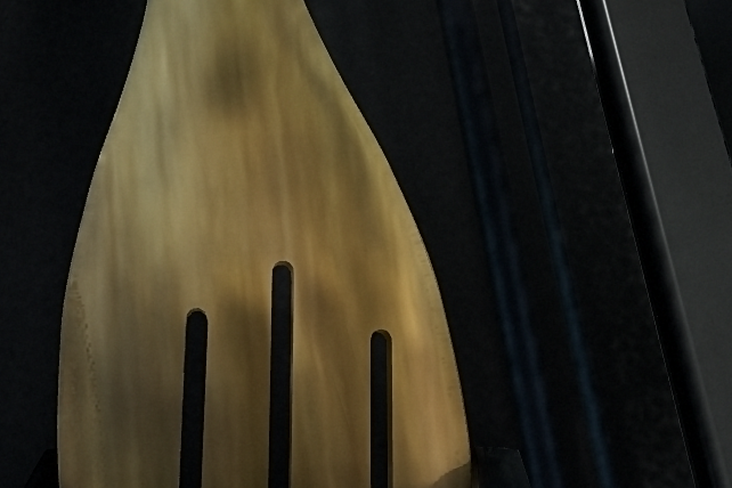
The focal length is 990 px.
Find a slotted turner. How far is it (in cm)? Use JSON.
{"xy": [295, 165], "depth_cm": 14.0}
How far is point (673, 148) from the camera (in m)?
0.239
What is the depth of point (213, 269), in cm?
13.5
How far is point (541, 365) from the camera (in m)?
0.205
